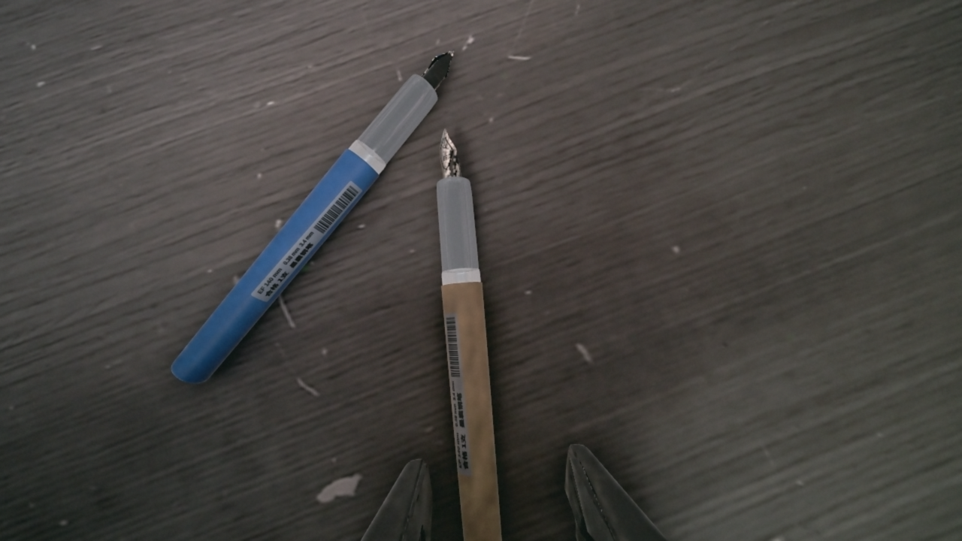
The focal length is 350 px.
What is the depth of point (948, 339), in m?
0.103
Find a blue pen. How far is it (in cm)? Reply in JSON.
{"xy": [297, 250], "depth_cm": 9.9}
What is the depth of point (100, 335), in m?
0.106
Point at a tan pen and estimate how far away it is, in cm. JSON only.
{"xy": [471, 319], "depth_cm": 9.4}
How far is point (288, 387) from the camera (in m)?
0.103
